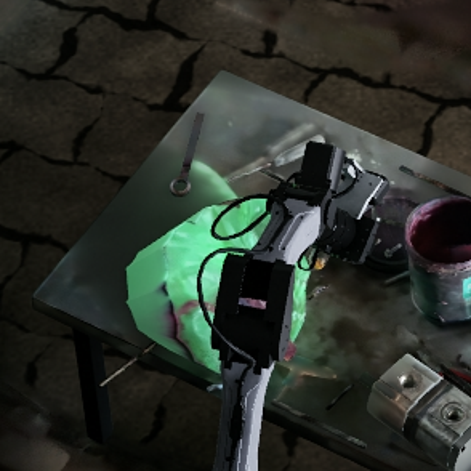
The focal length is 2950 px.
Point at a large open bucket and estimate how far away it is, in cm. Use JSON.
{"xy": [439, 258], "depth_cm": 427.6}
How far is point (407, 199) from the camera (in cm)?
437.7
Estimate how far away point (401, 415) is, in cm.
406.5
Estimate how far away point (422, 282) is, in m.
4.200
